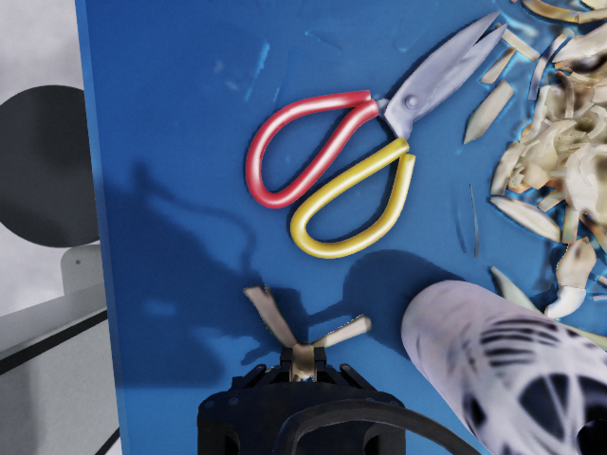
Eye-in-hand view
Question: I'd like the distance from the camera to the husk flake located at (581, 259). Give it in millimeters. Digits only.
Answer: 187

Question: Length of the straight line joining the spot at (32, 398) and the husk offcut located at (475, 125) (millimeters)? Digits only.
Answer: 524

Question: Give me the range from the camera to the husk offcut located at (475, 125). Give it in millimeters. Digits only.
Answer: 186

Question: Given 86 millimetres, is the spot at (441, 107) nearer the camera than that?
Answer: no

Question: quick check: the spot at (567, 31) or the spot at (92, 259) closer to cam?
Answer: spot at (567, 31)

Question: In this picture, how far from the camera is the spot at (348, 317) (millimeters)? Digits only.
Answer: 196

